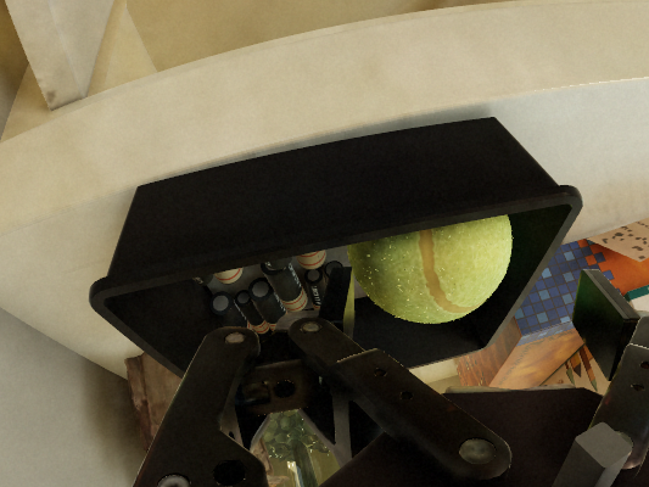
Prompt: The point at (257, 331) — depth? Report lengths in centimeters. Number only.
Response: 28.8

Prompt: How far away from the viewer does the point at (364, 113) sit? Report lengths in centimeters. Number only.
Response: 17.7

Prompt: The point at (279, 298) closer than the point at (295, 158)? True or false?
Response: False.

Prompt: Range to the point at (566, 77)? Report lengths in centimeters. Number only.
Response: 17.4

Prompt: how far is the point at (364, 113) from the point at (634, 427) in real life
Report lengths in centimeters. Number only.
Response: 14.1

